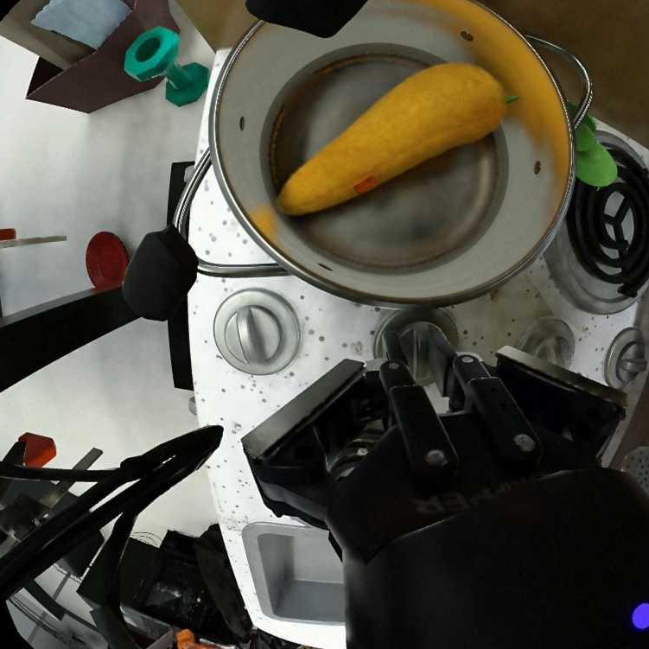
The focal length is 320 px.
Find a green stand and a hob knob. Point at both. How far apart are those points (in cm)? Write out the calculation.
Green stand: pixel (193, 79), depth ≈ 57.0 cm
Hob knob: pixel (261, 331), depth ≈ 17.0 cm
Offset across the image ≈ 70.5 cm
Depth offset = 57.0 - 17.0 = 40.0 cm
Distance = sqrt(offset across the image^2 + depth offset^2) = sqrt(70.5^2 + 40.0^2) = 81.1 cm
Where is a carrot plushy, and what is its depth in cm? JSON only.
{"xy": [417, 123], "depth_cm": 10.3}
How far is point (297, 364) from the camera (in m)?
0.19
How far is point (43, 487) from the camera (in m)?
0.87
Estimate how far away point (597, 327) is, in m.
0.19
